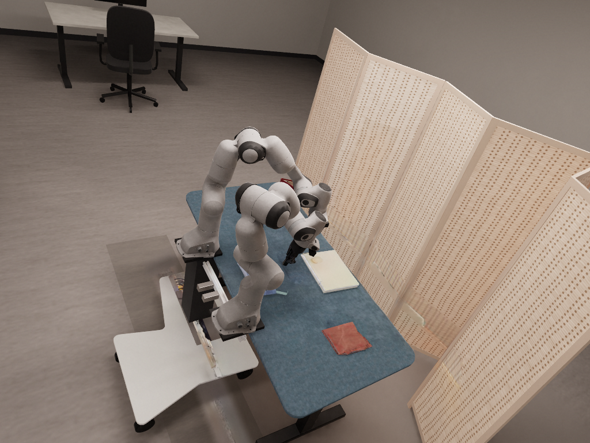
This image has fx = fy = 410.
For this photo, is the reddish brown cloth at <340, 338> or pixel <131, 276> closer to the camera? the reddish brown cloth at <340, 338>
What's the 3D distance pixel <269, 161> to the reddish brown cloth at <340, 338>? 0.89 metres
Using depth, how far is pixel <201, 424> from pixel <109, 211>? 1.91 metres
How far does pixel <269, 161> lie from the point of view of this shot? 1.88 metres
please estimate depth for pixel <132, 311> 2.66 metres
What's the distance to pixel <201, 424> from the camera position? 2.21 metres
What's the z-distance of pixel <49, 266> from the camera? 2.77 metres
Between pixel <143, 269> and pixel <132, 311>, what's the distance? 0.38 metres
